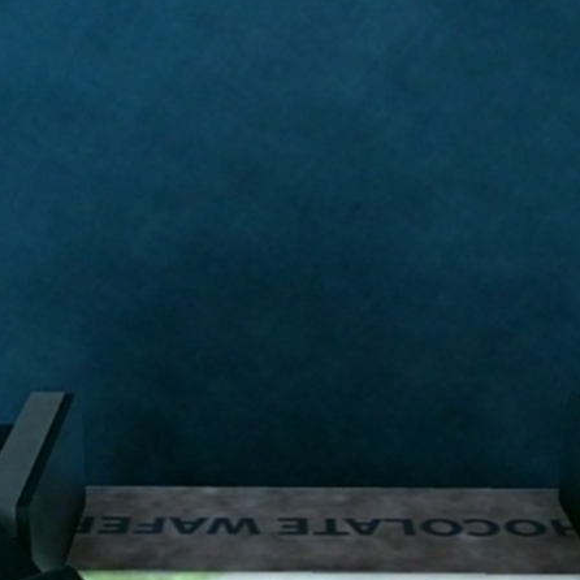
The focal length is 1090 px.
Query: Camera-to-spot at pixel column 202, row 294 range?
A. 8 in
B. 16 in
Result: A
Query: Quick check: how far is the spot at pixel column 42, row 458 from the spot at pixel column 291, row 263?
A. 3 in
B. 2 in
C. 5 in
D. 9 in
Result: A
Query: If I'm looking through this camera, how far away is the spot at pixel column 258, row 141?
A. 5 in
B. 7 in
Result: B
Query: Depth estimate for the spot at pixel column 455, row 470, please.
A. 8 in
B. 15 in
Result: A
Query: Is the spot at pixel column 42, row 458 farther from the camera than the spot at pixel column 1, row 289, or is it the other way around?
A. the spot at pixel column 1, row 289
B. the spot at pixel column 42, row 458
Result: A
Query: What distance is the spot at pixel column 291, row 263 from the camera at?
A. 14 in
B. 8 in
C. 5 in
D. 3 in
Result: B
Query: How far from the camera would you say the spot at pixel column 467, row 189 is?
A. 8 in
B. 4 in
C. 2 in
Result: A
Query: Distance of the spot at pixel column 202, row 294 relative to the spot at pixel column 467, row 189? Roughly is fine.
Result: 2 in.
